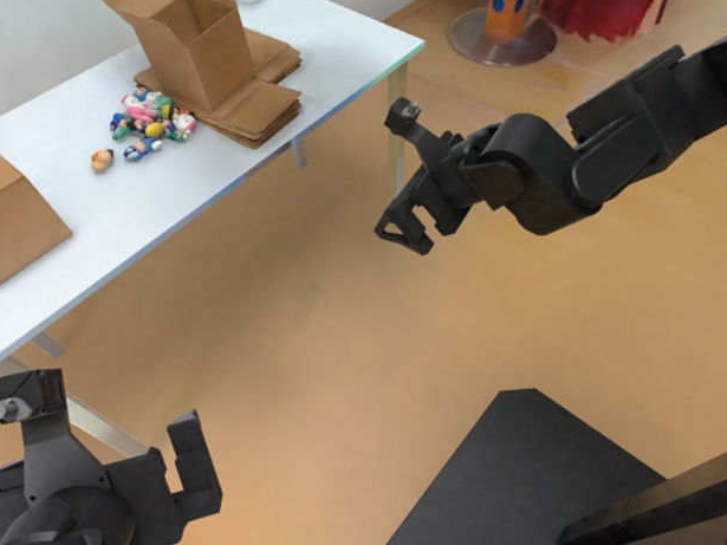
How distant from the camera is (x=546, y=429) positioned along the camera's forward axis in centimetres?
115.0

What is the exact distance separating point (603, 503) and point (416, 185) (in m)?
0.93

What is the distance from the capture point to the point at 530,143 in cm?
43.1

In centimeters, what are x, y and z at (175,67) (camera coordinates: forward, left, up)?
(103.3, 39.6, 43.1)

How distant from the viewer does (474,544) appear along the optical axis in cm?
102.4

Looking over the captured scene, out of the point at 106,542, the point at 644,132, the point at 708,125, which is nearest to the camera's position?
the point at 106,542

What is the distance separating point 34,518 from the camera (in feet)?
0.86

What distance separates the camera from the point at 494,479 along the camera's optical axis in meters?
1.09

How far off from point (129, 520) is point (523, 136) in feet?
1.36

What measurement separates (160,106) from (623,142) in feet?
3.19

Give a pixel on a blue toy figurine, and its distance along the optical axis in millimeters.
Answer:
(142, 150), 1034 millimeters

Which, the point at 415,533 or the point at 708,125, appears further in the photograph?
the point at 415,533

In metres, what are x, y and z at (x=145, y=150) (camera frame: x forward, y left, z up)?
(1.043, 0.462, 0.259)

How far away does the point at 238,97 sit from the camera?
1106 millimetres

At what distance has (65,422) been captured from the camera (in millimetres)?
286

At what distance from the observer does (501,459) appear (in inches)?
43.97

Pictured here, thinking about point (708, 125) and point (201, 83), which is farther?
point (201, 83)

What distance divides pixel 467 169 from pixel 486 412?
0.87m
